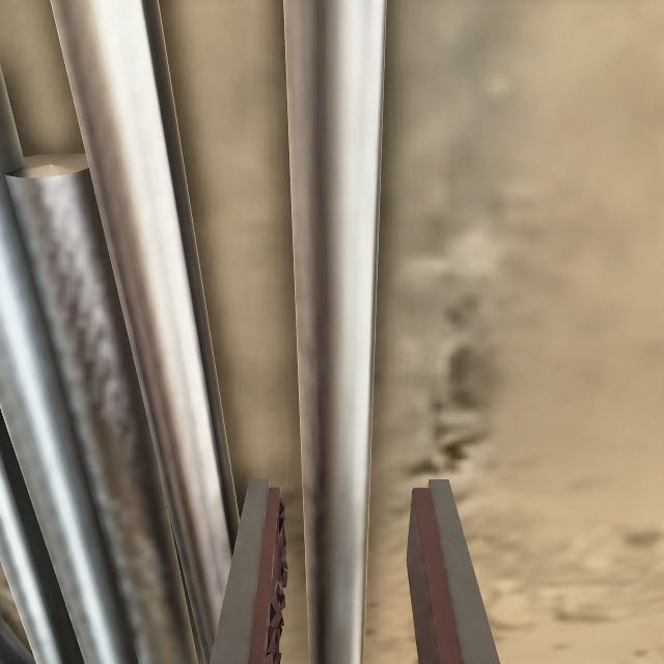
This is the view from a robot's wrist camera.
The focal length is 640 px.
Prompt: how about the silver metal rod at (334, 198), is it farther than 3.7 centimeters from the camera
(Y/N)
Response: Y.

Prompt: i need the depth for point (6, 280)
Reply in plain English.
Response: The depth is 8.9 centimeters.

Prompt: Does the camera see point (94, 423) from a shorter distance than point (341, 42)? (Y/N)
Response: N.

Prompt: camera to point (350, 371) distance pls
Reply in plain English.
Response: Point (350, 371) sits about 9.7 centimeters away.

